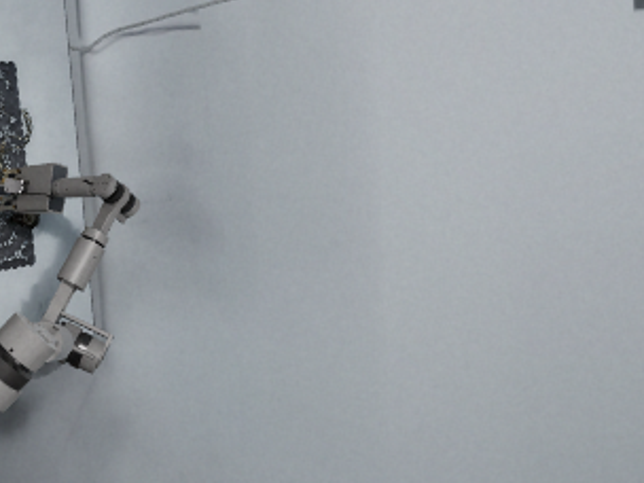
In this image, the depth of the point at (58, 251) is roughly 167 centimetres.
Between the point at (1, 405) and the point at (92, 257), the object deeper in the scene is the point at (92, 257).
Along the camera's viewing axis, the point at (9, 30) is 154 centimetres out.
